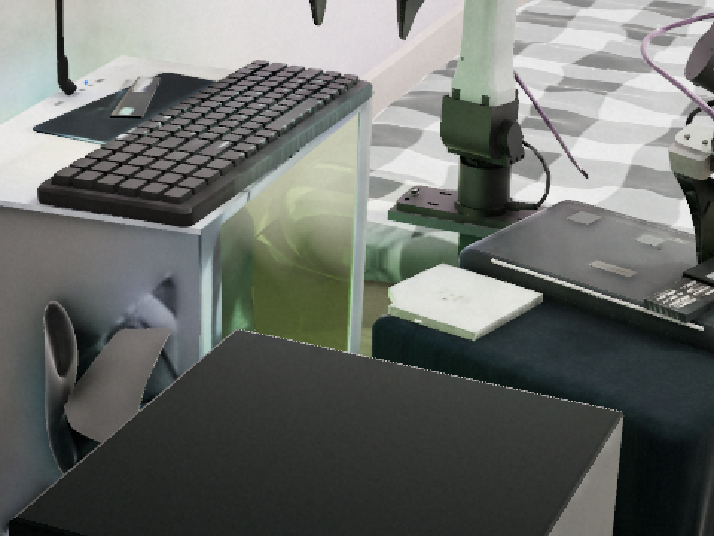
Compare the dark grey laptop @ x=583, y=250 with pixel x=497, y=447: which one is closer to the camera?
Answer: pixel x=497, y=447
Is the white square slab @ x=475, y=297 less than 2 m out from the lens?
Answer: yes
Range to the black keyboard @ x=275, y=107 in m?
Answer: 1.63
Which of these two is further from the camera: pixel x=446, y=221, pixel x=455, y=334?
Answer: pixel x=446, y=221
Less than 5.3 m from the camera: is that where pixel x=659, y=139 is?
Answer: yes
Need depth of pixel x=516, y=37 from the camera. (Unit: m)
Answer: 3.13
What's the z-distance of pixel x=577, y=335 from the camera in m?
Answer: 1.67
